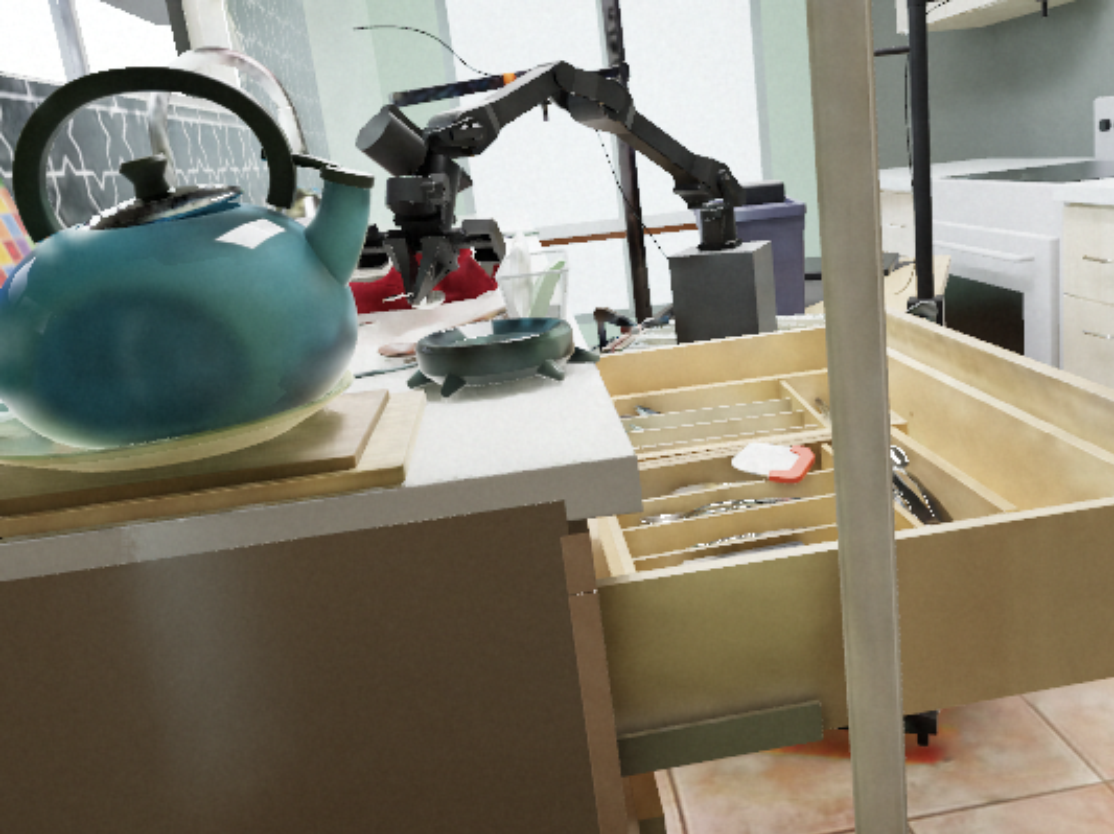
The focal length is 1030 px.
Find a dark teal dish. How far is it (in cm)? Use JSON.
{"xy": [531, 343], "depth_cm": 79.5}
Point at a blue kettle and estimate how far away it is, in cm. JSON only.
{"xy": [237, 287], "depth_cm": 55.6}
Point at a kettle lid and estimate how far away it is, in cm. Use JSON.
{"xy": [174, 201], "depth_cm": 58.3}
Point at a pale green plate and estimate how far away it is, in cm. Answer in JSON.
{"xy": [15, 444], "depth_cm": 62.1}
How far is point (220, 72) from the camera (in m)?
2.46
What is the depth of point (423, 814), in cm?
62.9
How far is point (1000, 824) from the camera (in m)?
1.63
